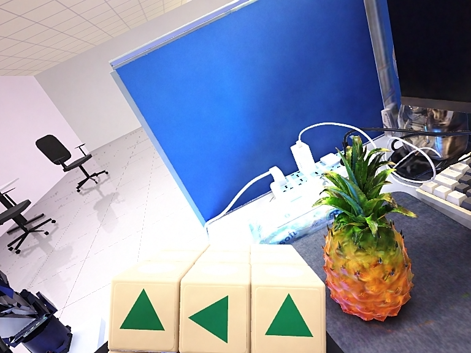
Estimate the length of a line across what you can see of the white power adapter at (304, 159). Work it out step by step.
Actual size ≈ 9.1 cm
Opposite edges: (297, 141), (310, 174)
Size in the image = √((310 - 297)² + (174 - 141)²) = 35 px
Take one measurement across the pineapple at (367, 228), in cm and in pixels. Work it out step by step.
Actual size ≈ 20.7 cm
Opposite edges: (352, 140), (384, 319)
Size in the image = √((384 - 352)² + (319 - 140)²) = 182 px
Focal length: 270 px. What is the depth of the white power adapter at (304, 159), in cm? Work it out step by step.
Depth = focal length × actual size / size in the image = 270 × 9.1 / 35 = 70.2 cm
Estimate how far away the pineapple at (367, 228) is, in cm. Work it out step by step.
Depth = focal length × actual size / size in the image = 270 × 20.7 / 182 = 30.7 cm
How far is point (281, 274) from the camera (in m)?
0.077
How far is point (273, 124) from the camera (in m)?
0.671
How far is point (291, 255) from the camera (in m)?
0.101
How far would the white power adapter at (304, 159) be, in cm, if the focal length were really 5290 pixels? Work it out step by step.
Depth = focal length × actual size / size in the image = 5290 × 9.1 / 35 = 1375.4 cm
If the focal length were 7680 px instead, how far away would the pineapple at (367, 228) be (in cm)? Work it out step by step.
Depth = focal length × actual size / size in the image = 7680 × 20.7 / 182 = 873.5 cm
